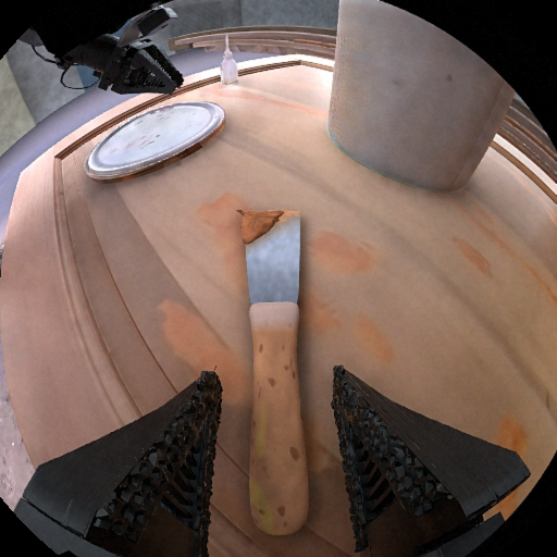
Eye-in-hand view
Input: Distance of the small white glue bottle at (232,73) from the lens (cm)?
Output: 32.4 cm
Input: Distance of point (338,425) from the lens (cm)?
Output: 8.0 cm
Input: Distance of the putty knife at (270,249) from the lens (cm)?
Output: 14.1 cm
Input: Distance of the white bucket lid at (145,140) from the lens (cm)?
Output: 21.5 cm
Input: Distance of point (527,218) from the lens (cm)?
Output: 17.8 cm
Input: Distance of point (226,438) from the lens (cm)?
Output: 9.5 cm
